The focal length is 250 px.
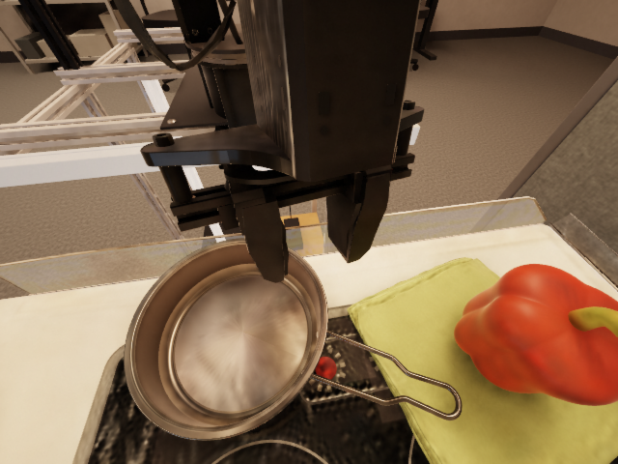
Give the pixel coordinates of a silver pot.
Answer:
(261, 338)

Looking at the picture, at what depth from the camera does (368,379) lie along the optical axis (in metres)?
0.130

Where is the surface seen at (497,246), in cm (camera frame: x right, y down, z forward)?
(14.7, 1.2, 19.1)

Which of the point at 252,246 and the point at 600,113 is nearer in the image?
the point at 252,246

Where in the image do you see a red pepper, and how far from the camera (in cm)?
(525, 349), 8.9 cm

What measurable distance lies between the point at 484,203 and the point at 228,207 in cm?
17.8

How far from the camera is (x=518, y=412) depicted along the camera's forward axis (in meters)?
0.116

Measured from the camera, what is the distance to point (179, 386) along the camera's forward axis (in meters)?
0.127

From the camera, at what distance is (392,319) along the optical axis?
0.475 ft

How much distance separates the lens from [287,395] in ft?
0.331

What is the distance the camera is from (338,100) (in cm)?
5.0

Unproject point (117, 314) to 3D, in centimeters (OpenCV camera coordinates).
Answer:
(-12.3, 5.3, 15.8)

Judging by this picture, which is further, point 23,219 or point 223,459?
point 23,219

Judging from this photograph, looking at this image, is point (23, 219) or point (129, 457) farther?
point (23, 219)

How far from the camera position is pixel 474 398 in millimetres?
119

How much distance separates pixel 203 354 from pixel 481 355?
0.142 m

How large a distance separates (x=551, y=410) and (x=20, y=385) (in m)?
0.272

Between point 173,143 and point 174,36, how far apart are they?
2.268ft

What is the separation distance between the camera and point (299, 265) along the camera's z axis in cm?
14.5
